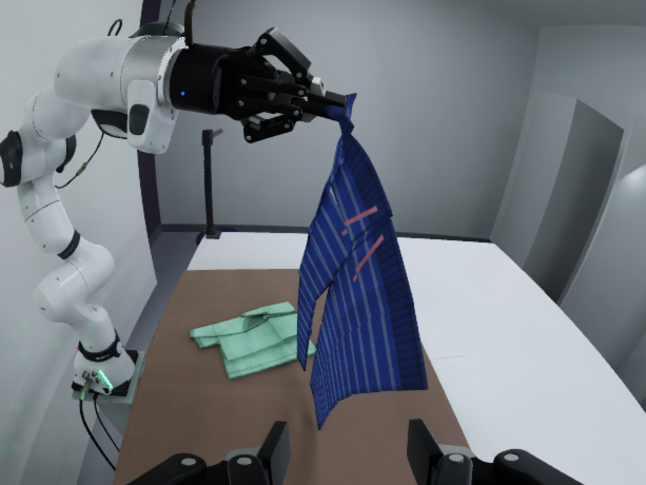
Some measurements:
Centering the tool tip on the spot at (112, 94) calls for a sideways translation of 24.3cm left.
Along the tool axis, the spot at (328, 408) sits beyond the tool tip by 33.8cm.
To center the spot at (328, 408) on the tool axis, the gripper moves 2.8cm left and 12.4cm down.
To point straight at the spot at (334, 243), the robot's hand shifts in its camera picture up.
